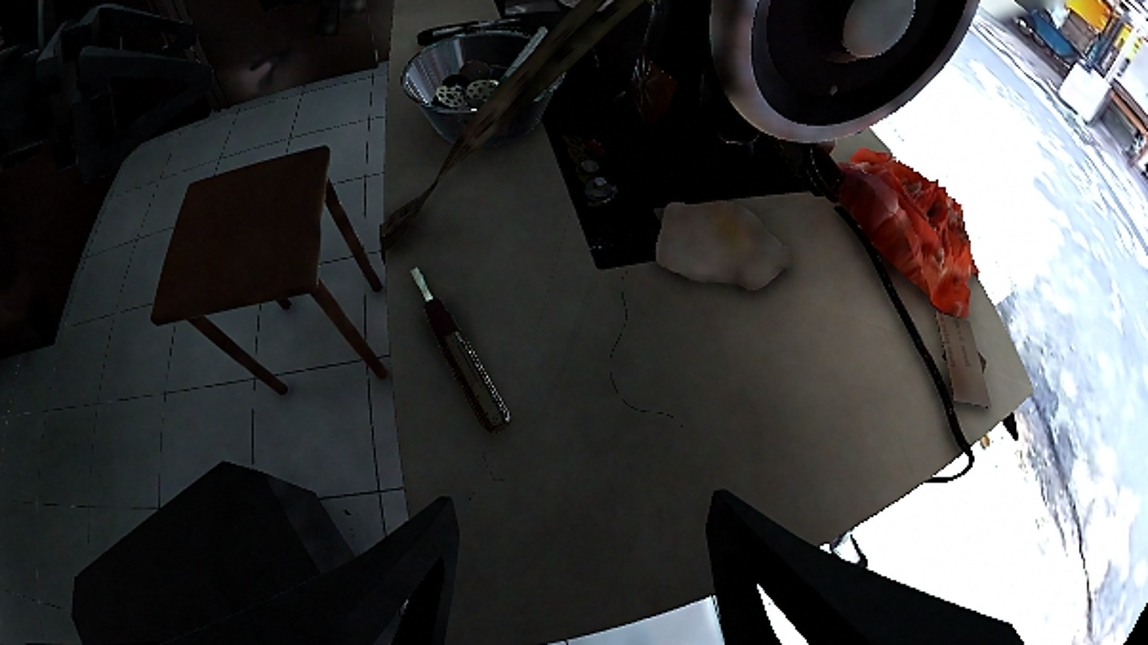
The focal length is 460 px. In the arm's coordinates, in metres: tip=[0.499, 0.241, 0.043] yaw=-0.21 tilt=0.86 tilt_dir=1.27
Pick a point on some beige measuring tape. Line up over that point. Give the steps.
Beige measuring tape: pixel (546, 67)
Going straight down, the gripper lands at: (562, 531)
Offset right in the picture ≈ -0.010 m
Offset up in the picture ≈ 0.162 m
Picture right, in the arm's axes = (cos(yaw), sin(yaw)) = (cos(-0.21), sin(-0.21)) = (0.978, -0.208)
Picture up, in the arm's axes = (-sin(yaw), cos(yaw)) = (0.208, 0.978)
Move = offset right × picture right + offset up × picture up = -0.010 × (0.978, -0.208) + 0.162 × (0.208, 0.978) = (0.024, 0.161) m
Target = tip + move = (0.499, 0.241) + (0.024, 0.161) = (0.523, 0.402) m
Distance to move = √(0.024² + 0.161²) = 0.163 m
Lined up before the move (within 0.02 m)? 0.163 ≥ 0.02, so no
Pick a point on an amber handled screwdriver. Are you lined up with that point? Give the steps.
Amber handled screwdriver: pixel (489, 401)
Going straight down, the gripper lands at: (562, 531)
Offset right in the picture ≈ -0.029 m
Offset up in the picture ≈ 0.049 m
Picture right, in the arm's axes = (cos(yaw), sin(yaw)) = (cos(-0.21), sin(-0.21)) = (0.978, -0.208)
Picture up, in the arm's axes = (-sin(yaw), cos(yaw)) = (0.208, 0.978)
Move = offset right × picture right + offset up × picture up = -0.029 × (0.978, -0.208) + 0.049 × (0.208, 0.978) = (-0.018, 0.054) m
Target = tip + move = (0.499, 0.241) + (-0.018, 0.054) = (0.481, 0.295) m
Distance to move = √((-0.018)² + 0.054²) = 0.057 m
Lined up (within 0.02 m)? 0.057 ≥ 0.02, so no
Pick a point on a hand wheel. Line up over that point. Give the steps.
Hand wheel: pixel (868, 23)
Going straight down, the gripper lands at: (562, 531)
Offset right in the picture ≈ 0.102 m
Offset up in the picture ≈ 0.134 m
Picture right, in the arm's axes = (cos(yaw), sin(yaw)) = (cos(-0.21), sin(-0.21)) = (0.978, -0.208)
Picture up, in the arm's axes = (-sin(yaw), cos(yaw)) = (0.208, 0.978)
Move = offset right × picture right + offset up × picture up = 0.102 × (0.978, -0.208) + 0.134 × (0.208, 0.978) = (0.128, 0.110) m
Target = tip + move = (0.499, 0.241) + (0.128, 0.110) = (0.627, 0.351) m
Distance to move = √(0.128² + 0.110²) = 0.169 m
Lined up before the move (within 0.02 m)? 0.169 ≥ 0.02, so no
